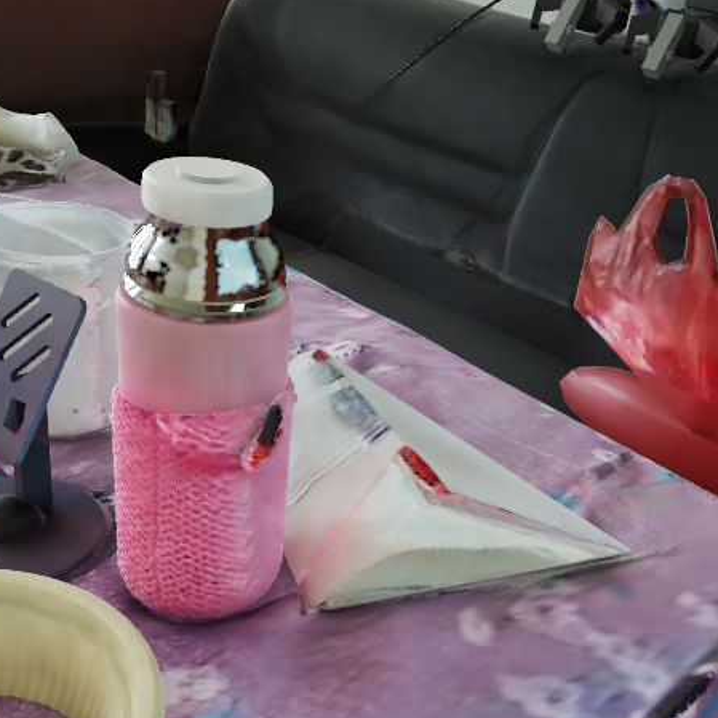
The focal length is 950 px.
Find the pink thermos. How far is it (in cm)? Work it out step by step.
Location: (197, 408)
Opposite edges: (112, 411), (290, 419)
Apparent span = √((290 - 112)² + (419 - 411)²) = 178 px
True span ≈ 7.2 cm
Depth = focal length · true span / apparent span = 950 · 7.2 / 178 = 38.4 cm
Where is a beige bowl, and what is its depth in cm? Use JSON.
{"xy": [103, 653], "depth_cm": 34.9}
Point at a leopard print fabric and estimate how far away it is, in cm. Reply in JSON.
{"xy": [29, 168], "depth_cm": 86.0}
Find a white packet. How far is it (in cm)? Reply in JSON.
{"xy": [386, 467], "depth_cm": 48.0}
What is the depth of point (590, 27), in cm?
153.2
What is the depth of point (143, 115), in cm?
209.7
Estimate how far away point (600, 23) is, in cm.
153.2
